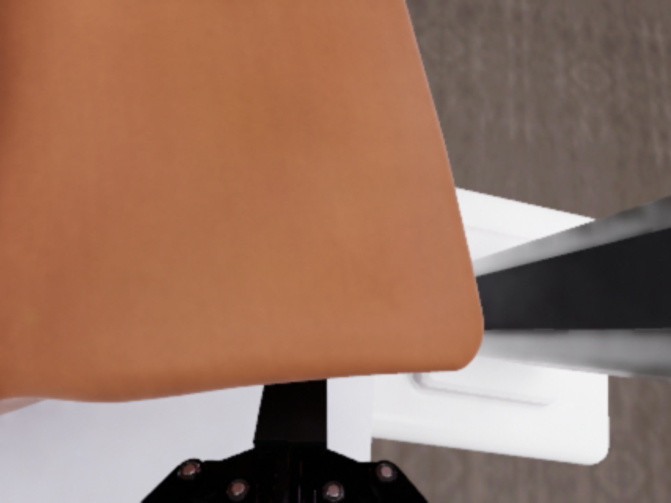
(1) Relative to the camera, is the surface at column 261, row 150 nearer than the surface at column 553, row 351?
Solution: yes
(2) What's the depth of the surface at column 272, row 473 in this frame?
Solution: I'd estimate 3.0 in.
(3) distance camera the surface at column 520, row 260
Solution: Approximately 22.2 in.
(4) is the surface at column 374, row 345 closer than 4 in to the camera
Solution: yes
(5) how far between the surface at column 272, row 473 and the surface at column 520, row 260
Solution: Looks like 22.2 in.
